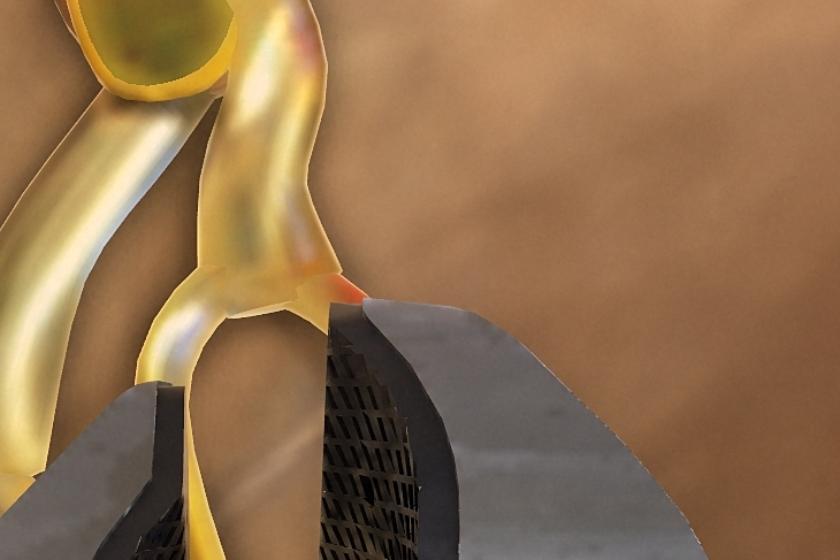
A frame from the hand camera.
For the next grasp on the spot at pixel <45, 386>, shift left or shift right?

left

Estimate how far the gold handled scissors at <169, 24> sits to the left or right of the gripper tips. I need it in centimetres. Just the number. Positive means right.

-1

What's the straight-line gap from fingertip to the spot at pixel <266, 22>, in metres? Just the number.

0.04

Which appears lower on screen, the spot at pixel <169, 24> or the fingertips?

the fingertips

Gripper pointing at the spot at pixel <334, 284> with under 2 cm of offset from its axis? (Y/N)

Y

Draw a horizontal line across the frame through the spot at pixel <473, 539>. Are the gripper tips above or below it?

above

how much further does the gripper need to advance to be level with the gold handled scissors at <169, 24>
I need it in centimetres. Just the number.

3

